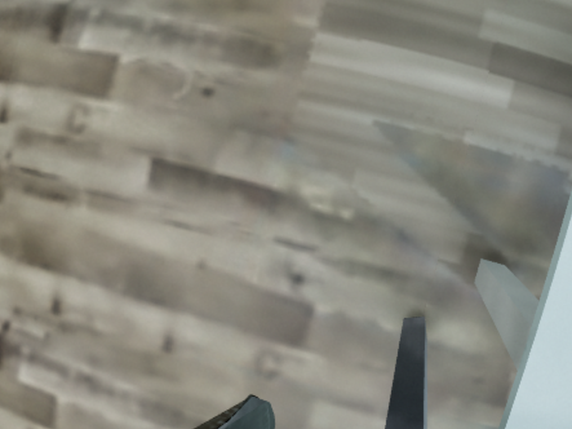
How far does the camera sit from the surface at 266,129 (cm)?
115.6

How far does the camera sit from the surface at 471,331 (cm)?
108.2

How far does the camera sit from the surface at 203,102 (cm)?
118.4

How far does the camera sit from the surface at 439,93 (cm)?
107.5

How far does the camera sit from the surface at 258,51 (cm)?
115.2

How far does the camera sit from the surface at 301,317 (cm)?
115.9

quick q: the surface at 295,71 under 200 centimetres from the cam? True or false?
True

